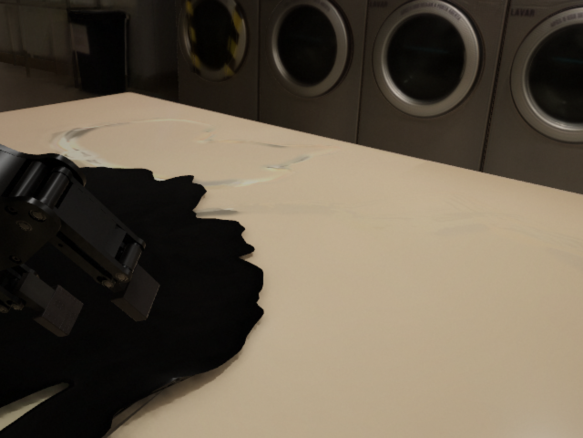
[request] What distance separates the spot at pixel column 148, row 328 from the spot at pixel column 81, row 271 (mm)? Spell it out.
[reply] one hundred sixteen millimetres
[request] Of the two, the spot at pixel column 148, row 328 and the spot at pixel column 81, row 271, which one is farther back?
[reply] the spot at pixel column 81, row 271
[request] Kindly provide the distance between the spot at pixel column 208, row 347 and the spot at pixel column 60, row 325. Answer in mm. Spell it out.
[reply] one hundred fifty-seven millimetres
